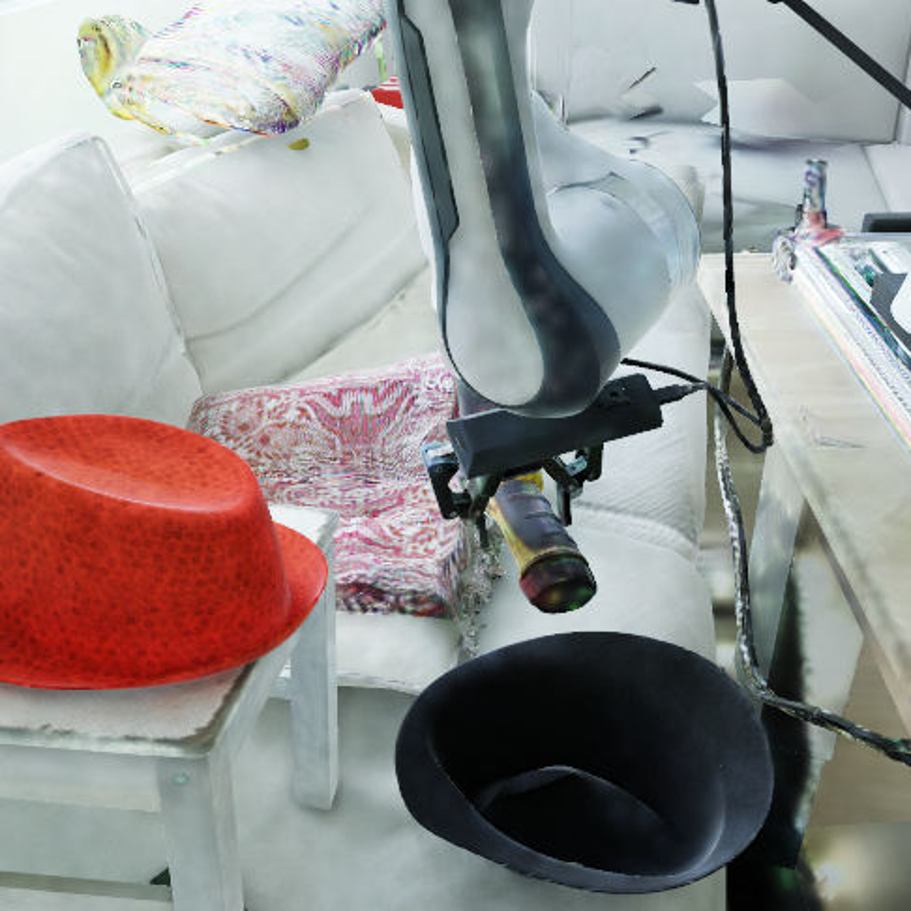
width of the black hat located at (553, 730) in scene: 26.7cm
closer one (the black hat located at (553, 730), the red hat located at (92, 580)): The red hat
